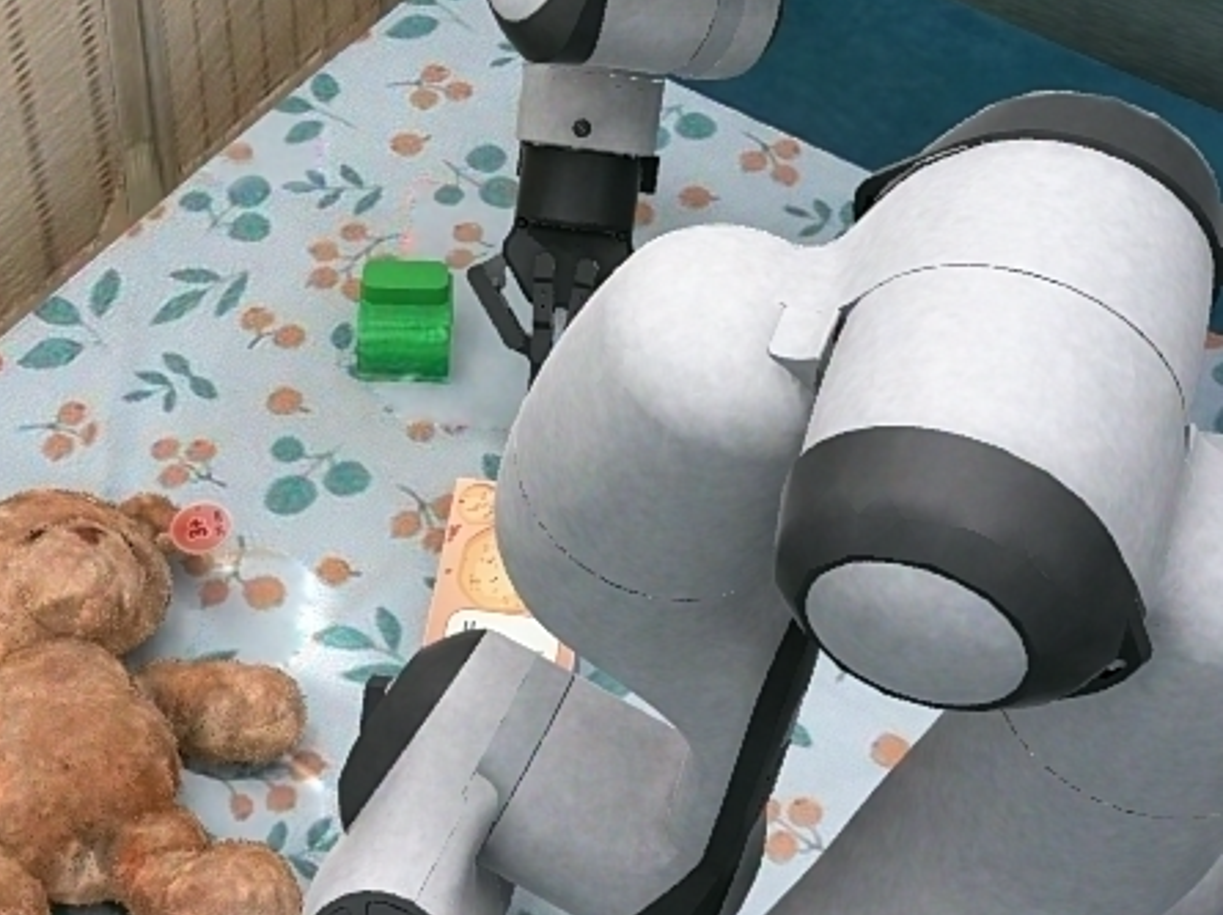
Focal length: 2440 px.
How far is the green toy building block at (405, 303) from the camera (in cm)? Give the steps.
Physical size ≈ 8.3 cm
Edge pixels: (403, 381), (407, 261)
Size in pixels = √((407 - 403)² + (381 - 261)²) = 120 px
Distance from the camera = focal length × physical size / size in pixels = 2440 × 8.3 / 120 = 168.8 cm
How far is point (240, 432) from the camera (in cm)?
166.3
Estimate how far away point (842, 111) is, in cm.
186.6
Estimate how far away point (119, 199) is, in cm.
209.6
